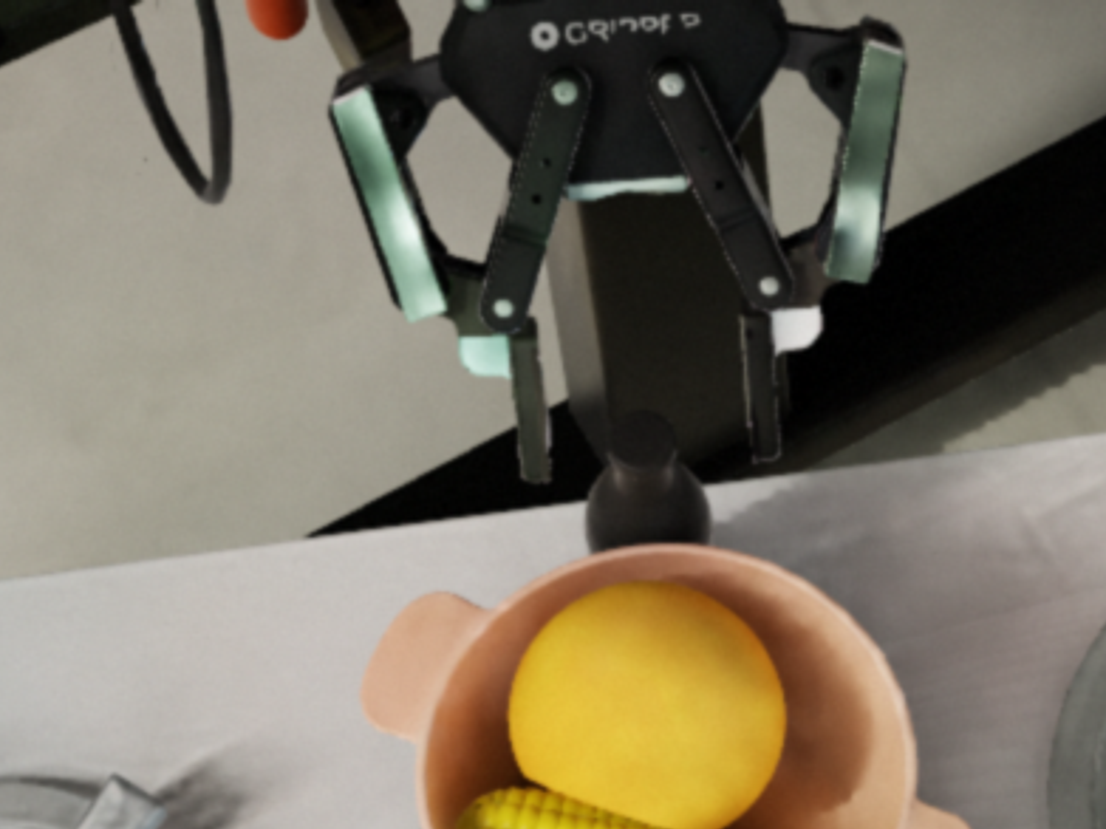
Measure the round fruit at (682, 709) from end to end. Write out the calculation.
True span ≈ 6.6 cm
Edges: (523, 657), (783, 743)
Span in pixels = √((783 − 523)² + (743 − 657)²) = 274 px
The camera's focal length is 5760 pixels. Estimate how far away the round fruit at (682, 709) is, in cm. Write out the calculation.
Distance = focal length × true span ÷ span in pixels = 5760 × 6.6 ÷ 274 = 138.7 cm
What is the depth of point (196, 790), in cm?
146.2
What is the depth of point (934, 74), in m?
2.560
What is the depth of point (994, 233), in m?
2.416
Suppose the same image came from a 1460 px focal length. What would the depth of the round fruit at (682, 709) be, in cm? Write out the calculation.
Distance = focal length × true span ÷ span in pixels = 1460 × 6.6 ÷ 274 = 35.2 cm
